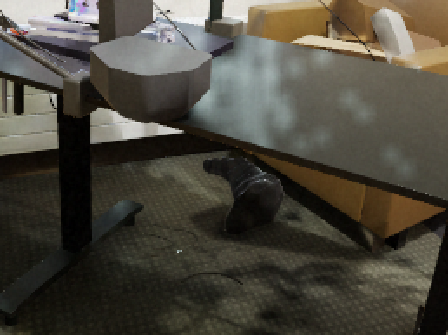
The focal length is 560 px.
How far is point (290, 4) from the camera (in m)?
2.22
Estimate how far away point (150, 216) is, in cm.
201.2
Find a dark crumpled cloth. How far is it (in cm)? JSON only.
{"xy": [256, 188], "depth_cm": 201.6}
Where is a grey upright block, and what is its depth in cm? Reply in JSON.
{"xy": [134, 2], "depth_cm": 115.9}
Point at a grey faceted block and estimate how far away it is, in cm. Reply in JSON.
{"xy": [132, 78], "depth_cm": 93.0}
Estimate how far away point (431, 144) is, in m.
0.97
